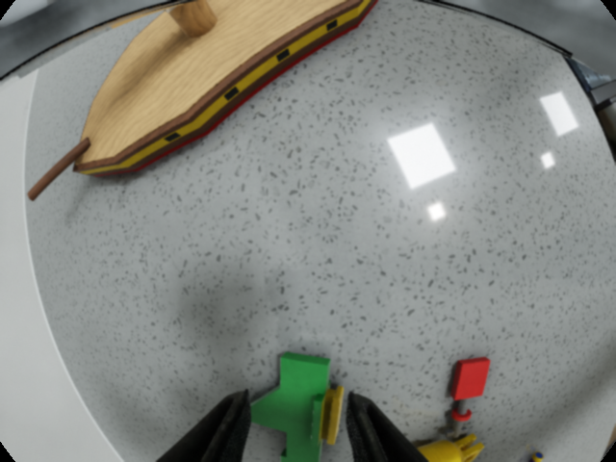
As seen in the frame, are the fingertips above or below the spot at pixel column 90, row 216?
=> below
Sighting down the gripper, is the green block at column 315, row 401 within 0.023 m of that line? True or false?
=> true
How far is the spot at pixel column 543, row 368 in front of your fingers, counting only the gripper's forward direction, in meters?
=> 0.02 m
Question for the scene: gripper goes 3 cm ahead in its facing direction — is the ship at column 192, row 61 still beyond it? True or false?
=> false
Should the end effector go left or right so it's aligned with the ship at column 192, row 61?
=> left
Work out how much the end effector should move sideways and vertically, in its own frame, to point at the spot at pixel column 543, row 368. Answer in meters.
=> right 0.17 m, down 0.02 m
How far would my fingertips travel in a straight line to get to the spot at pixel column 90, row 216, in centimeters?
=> 19 cm
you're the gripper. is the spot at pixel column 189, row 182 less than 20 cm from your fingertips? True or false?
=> true
